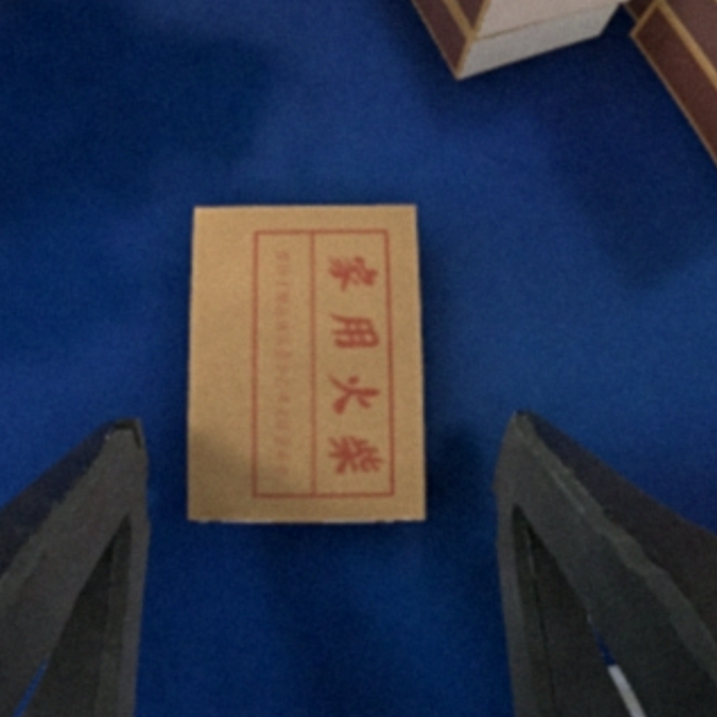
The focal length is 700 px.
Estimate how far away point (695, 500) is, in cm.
11.4
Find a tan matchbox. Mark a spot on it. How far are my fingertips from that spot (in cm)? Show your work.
Where the fingertips would meet: at (320, 452), depth ≈ 9.9 cm
Tan matchbox: at (329, 317), depth ≈ 10.8 cm
Forward = object depth - fingertip depth = 10.8 - 9.9 = 0.9 cm
Right of the fingertips ≈ 0.1 cm
Down from the fingertips ≈ -1.9 cm
Total distance = √(forward² + right² + down²) = √(0.9² + 0.1² + (-1.9)²) = 2.1 cm
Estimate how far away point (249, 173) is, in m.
0.130
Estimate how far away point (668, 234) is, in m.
0.126
